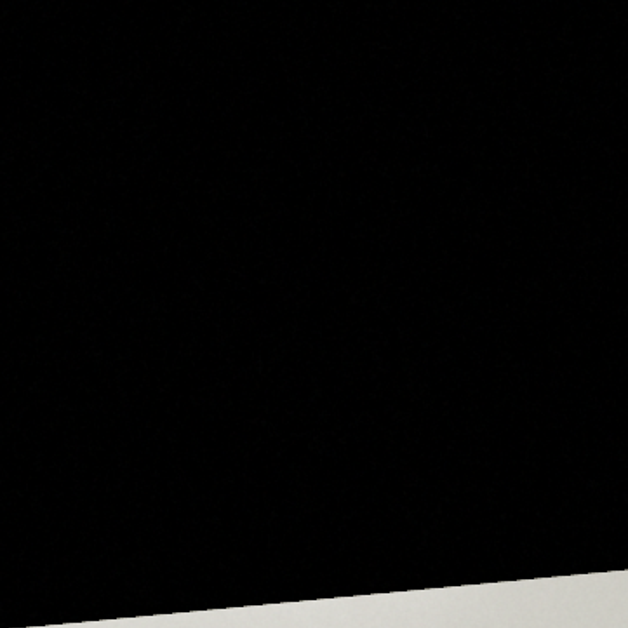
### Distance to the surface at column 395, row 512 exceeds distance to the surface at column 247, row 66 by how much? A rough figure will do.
62 cm

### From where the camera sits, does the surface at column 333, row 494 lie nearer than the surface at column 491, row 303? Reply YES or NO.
NO

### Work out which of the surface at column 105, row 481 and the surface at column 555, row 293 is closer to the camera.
the surface at column 555, row 293

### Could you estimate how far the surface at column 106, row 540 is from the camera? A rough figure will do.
121 cm

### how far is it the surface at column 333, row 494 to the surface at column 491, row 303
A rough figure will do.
46 cm

